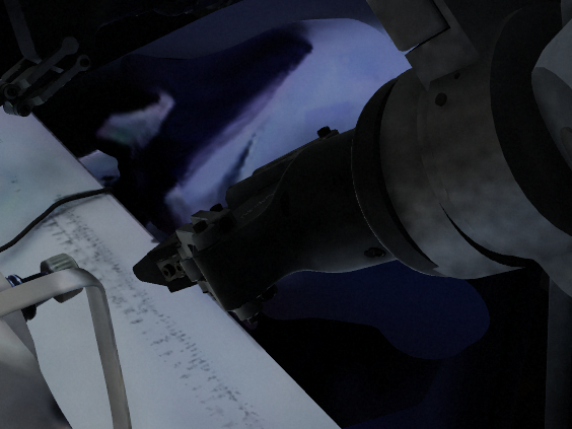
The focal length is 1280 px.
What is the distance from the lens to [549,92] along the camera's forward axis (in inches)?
13.50

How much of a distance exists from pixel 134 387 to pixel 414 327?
0.183 meters

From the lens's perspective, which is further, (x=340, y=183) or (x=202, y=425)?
(x=202, y=425)

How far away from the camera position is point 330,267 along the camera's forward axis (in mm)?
461

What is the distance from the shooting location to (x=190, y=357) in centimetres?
70.7

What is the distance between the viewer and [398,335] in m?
0.760

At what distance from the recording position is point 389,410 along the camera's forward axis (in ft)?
2.804

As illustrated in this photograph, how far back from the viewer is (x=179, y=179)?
844 millimetres

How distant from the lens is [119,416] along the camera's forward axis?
0.429 metres

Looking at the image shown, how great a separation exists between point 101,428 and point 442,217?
0.327 meters

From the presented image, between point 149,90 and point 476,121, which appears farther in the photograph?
point 149,90

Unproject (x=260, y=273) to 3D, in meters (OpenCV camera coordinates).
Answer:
(-0.009, 0.021, 0.460)

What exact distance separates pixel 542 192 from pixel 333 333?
486mm

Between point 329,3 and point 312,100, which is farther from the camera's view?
point 329,3

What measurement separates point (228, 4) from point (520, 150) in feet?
1.614

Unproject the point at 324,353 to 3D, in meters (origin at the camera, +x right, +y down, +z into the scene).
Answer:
(0.025, 0.092, 0.843)

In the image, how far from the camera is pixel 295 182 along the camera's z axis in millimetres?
453
